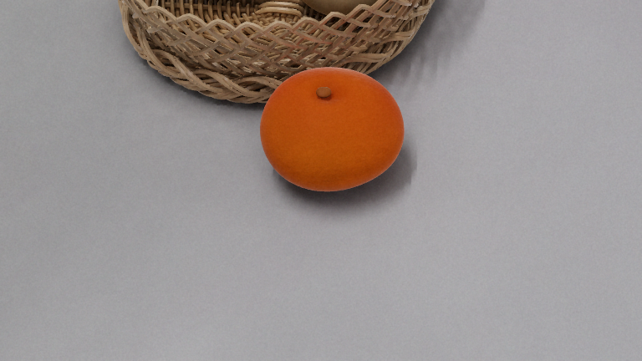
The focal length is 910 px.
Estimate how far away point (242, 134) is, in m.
0.53
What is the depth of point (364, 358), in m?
0.43
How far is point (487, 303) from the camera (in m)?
0.45
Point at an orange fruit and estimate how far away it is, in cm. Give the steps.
Location: (298, 130)
Opposite edges: (260, 129), (404, 129)
Span in the image = 404 - 260 = 144 px
Real span ≈ 7.6 cm
Depth = focal length * real span / span in the image = 910 * 7.6 / 144 = 48.0 cm
